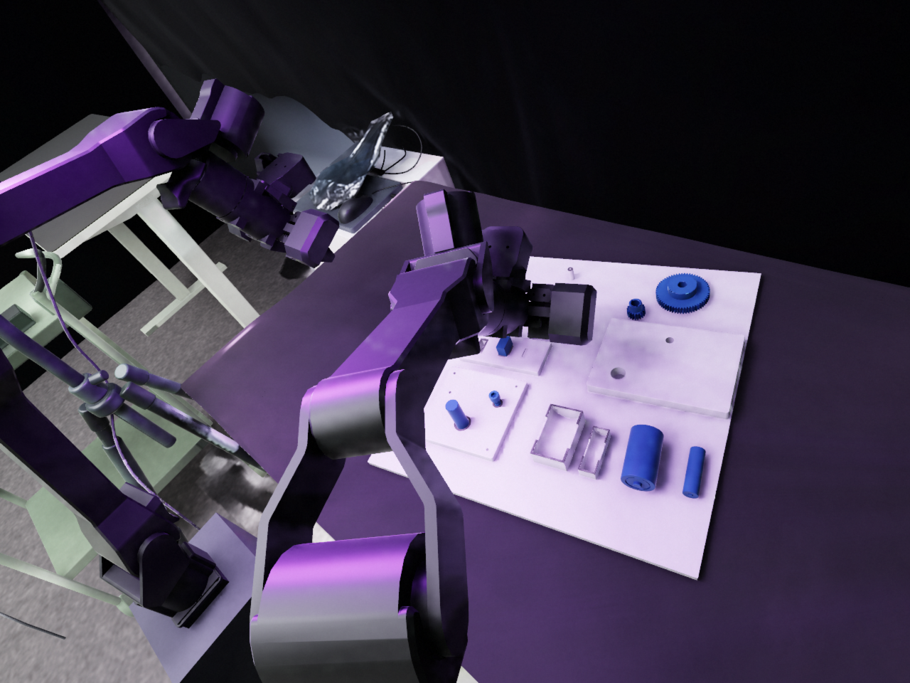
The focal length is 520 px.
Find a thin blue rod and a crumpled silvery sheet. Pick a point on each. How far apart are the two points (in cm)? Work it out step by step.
Thin blue rod: at (694, 486), depth ≈ 49.7 cm
Crumpled silvery sheet: at (367, 155), depth ≈ 152.4 cm
Difference across the image ≈ 83.2 cm
Depth difference = 152.4 - 49.7 = 102.7 cm
Straight-line distance = sqrt(difference across the image^2 + depth difference^2) = sqrt(83.2^2 + 102.7^2) = 132.2 cm
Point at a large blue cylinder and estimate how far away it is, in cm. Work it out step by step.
Pixel: (634, 466)
Edges: (636, 490), (647, 425)
Size in the image = sqrt((647 - 636)^2 + (490 - 425)^2) = 66 px
Real size ≈ 6.5 cm
Depth = focal length * real size / size in the image = 520 * 6.5 / 66 = 51.2 cm
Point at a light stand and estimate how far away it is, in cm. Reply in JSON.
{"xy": [99, 404], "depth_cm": 76.3}
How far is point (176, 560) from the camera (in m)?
0.55
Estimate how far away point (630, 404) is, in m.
0.59
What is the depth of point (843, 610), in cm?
42.0
